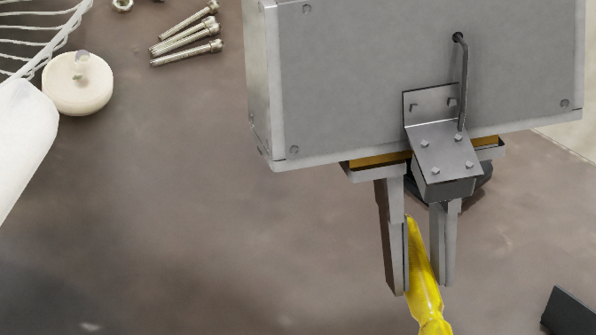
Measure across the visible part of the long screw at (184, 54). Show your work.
Real size ≈ 4.6 cm
Endpoints: (150, 64), (223, 43)
Size in pixels = √((223 − 150)² + (64 − 43)²) = 76 px
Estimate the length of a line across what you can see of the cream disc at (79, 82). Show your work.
Real size ≈ 4.1 cm
Endpoints: (41, 82), (112, 82)
Size in pixels = 112 − 41 = 71 px
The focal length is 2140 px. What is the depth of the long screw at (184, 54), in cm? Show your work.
Depth = focal length × real size ÷ size in pixels = 2140 × 4.6 ÷ 76 = 129.5 cm
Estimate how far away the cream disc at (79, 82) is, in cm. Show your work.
Depth = focal length × real size ÷ size in pixels = 2140 × 4.1 ÷ 71 = 123.6 cm
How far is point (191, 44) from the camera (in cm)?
127.2
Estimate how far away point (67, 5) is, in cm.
128.5
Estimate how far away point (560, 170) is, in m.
1.231
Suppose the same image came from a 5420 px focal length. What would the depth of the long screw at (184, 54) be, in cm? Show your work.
Depth = focal length × real size ÷ size in pixels = 5420 × 4.6 ÷ 76 = 328.1 cm
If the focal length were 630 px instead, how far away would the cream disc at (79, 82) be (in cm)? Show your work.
Depth = focal length × real size ÷ size in pixels = 630 × 4.1 ÷ 71 = 36.4 cm
